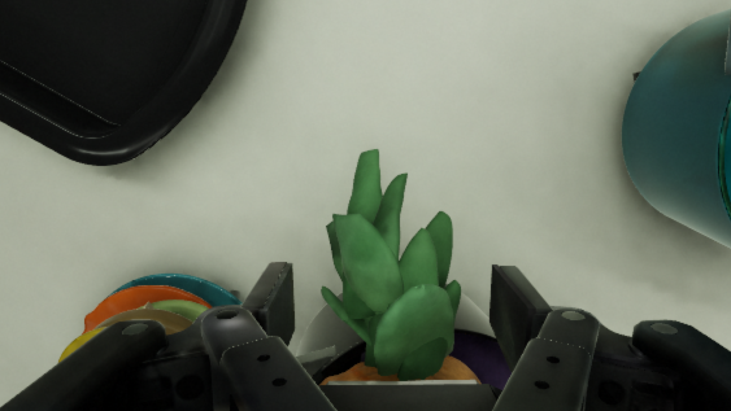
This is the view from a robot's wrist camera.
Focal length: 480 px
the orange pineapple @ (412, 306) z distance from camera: 13.5 cm
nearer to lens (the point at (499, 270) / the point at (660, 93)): The point at (499, 270)
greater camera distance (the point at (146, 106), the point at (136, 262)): The point at (136, 262)
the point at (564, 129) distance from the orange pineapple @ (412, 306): 15.3 cm
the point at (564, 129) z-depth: 24.0 cm
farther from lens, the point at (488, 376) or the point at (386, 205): The point at (488, 376)
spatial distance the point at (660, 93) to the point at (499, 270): 12.0 cm
